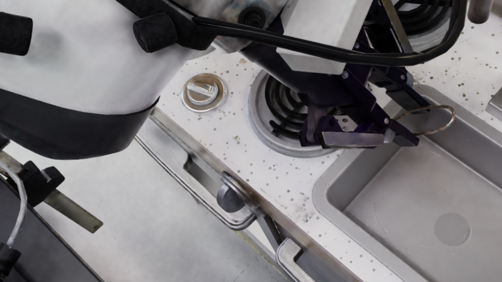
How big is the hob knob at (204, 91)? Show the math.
True span ≈ 3.5 cm
Endpoints: (187, 91), (217, 91)
Apparent span = 217 - 187 = 30 px
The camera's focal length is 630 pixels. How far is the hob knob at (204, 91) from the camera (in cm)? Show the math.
Depth = focal length · true span / apparent span = 630 · 3.5 / 30 = 73.5 cm
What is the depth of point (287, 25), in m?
0.375
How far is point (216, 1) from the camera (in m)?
0.305
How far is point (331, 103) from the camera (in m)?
0.468
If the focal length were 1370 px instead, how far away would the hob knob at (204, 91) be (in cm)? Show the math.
Depth = focal length · true span / apparent span = 1370 · 3.5 / 30 = 159.8 cm
